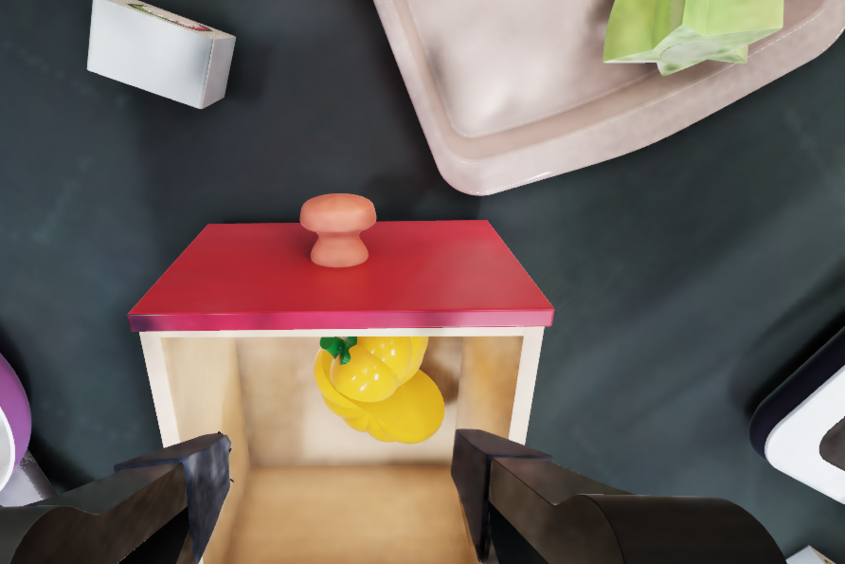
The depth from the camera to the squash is 19.9 cm.
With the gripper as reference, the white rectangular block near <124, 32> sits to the left.
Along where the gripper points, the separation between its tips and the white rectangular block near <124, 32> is 5.9 cm.
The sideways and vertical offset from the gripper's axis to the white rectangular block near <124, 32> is 6.7 cm left and 11.2 cm up.
